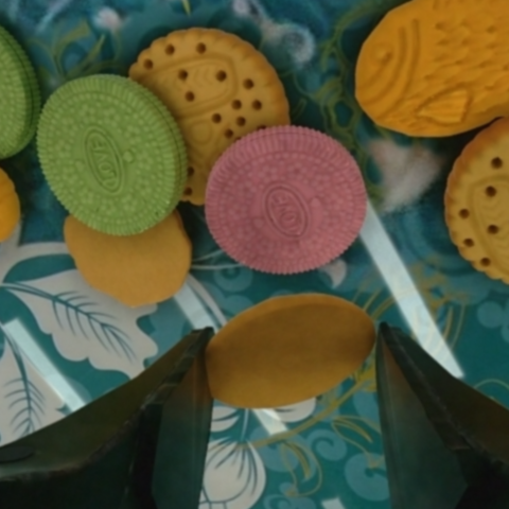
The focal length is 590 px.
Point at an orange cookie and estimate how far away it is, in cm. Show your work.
Pixel: (321, 335)
Edge pixels: (205, 366), (375, 332)
Size in pixels = √((375 - 205)² + (366 - 332)²) = 173 px
True size ≈ 4.0 cm
Distance from the camera = focal length · true size / size in pixels = 590 · 4.0 / 173 = 13.6 cm
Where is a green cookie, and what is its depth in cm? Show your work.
Pixel: (101, 155)
Edge pixels: (69, 81), (155, 224)
Size in pixels = √((155 - 69)² + (224 - 81)²) = 167 px
True size ≈ 4.4 cm
Distance from the camera = focal length · true size / size in pixels = 590 · 4.4 / 167 = 15.5 cm
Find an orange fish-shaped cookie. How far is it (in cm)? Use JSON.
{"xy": [423, 60], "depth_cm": 13.9}
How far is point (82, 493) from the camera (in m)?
0.068
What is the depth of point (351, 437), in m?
0.208
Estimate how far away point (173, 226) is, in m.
0.178
